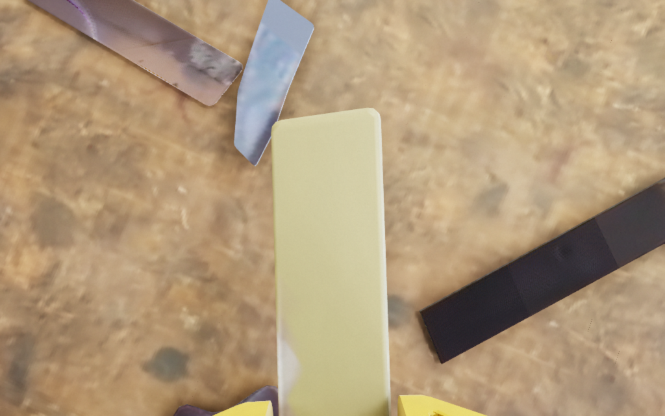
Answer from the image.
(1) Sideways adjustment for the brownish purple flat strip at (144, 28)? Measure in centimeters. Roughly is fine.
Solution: 5cm to the left.
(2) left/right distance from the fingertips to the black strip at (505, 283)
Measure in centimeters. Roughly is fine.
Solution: 5cm to the right.
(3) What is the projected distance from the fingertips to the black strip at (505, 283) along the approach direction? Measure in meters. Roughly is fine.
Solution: About 0.05m.
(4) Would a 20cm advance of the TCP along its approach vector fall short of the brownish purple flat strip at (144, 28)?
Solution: No.
